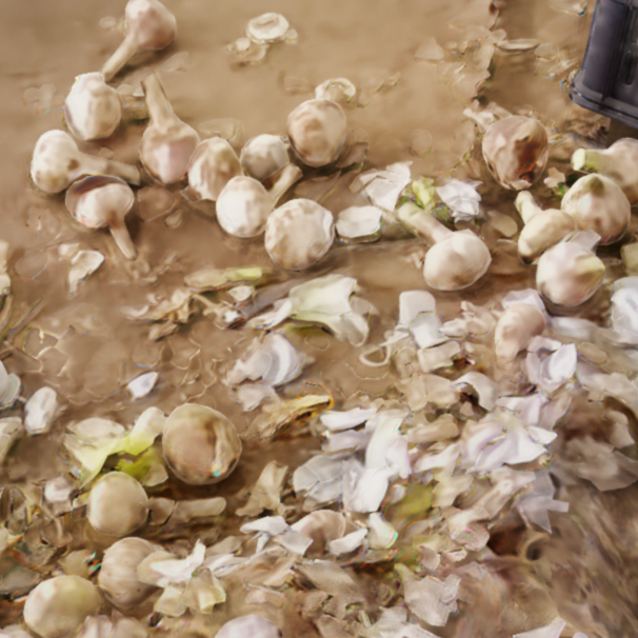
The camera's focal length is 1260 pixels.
Comparing the surface at <501, 130> with the surface at <85, 439>, the object at greater depth is the surface at <501, 130>.
As far as I can tell, the surface at <37, 231> is 100.7 centimetres from the camera.
The nearer to the camera, of the surface at <567, 30> and the surface at <8, 440>, is the surface at <8, 440>.
The depth of the surface at <401, 475> is 77.7 centimetres.
In this image, the depth of the surface at <350, 542> is roughly 73.6 centimetres.
